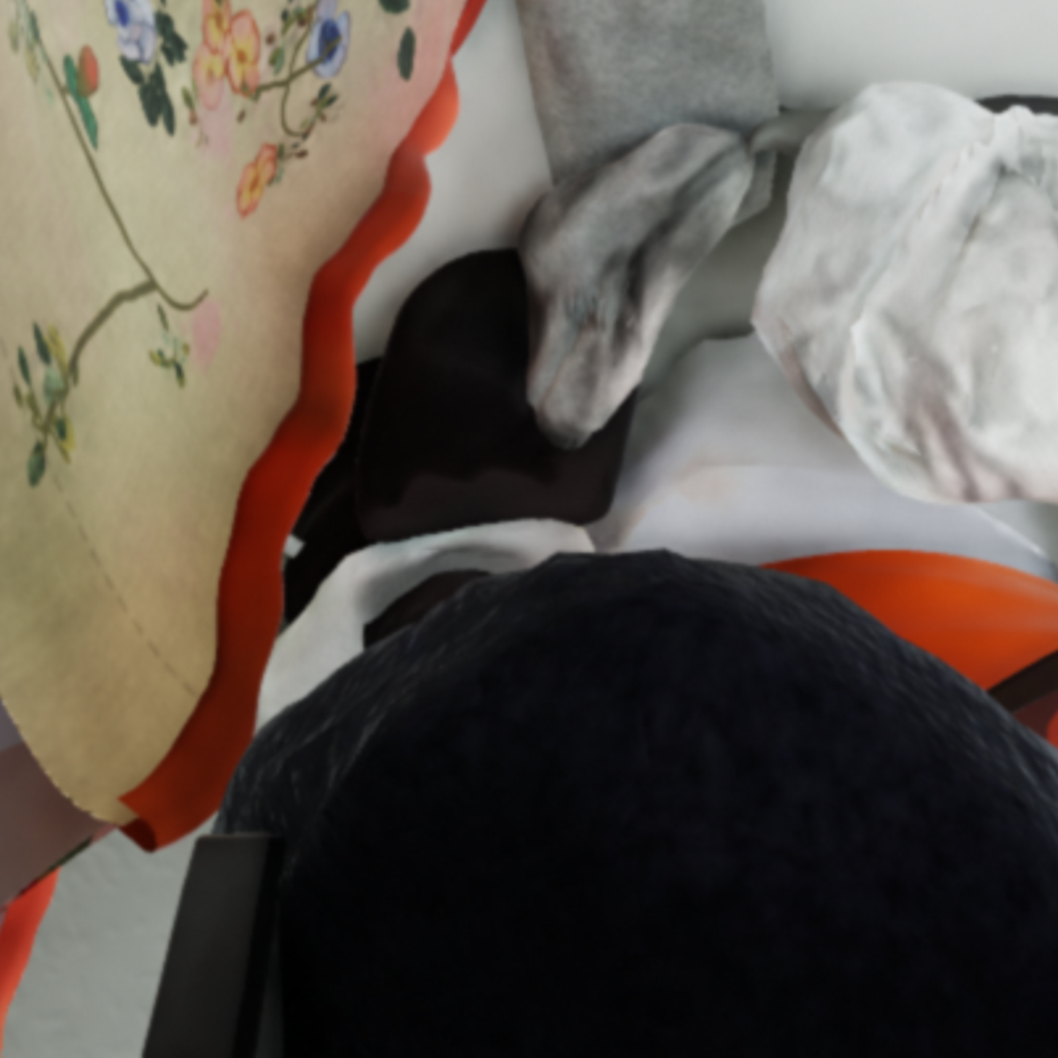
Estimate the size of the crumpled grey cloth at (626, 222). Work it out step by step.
Actual span ~ 10.8 cm
Edges: (526, 398), (682, 124)
Apparent span = sqrt((682 - 526)**2 + (398 - 124)**2) = 315 px
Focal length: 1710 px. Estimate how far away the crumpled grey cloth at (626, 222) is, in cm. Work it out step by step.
Depth = focal length * actual span / apparent span = 1710 * 10.8 / 315 = 58.6 cm
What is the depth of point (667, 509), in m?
0.579
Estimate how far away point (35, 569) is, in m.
0.229
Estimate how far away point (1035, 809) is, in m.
0.114
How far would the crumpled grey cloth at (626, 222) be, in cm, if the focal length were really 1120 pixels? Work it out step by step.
Depth = focal length * actual span / apparent span = 1120 * 10.8 / 315 = 38.4 cm
